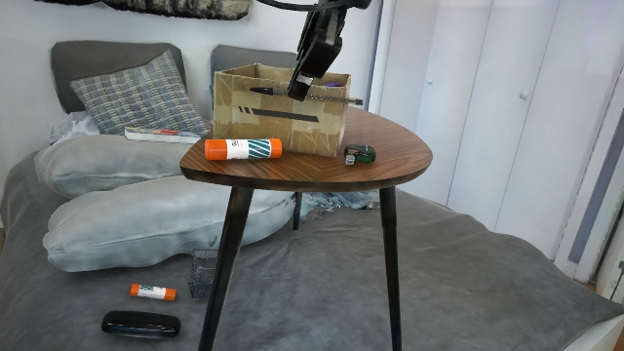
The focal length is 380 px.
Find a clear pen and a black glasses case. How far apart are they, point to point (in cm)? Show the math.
Clear pen: pixel (344, 100), depth: about 48.0 cm
Black glasses case: pixel (144, 321), depth: about 80.4 cm
Difference across the image: about 56.8 cm
Depth difference = 80.4 - 48.0 = 32.4 cm
Distance = sqrt(difference across the image^2 + depth difference^2) = sqrt(56.8^2 + 32.4^2) = 65.4 cm
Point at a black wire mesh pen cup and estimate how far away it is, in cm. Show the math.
Location: (200, 294)
Edges: (199, 300), (205, 248)
Size in pixels = sqrt((205 - 199)^2 + (300 - 248)^2) = 52 px
True size: about 13.2 cm
Distance from the camera = focal length * true size / size in pixels = 380 * 13.2 / 52 = 96.5 cm
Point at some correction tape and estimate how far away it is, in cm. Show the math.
Location: (353, 154)
Edges: (344, 154), (376, 154)
Size in pixels = 376 - 344 = 32 px
True size: about 4.8 cm
Distance from the camera = focal length * true size / size in pixels = 380 * 4.8 / 32 = 57.0 cm
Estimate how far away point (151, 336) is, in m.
0.797
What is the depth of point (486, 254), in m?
1.283
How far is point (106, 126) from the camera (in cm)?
171.9
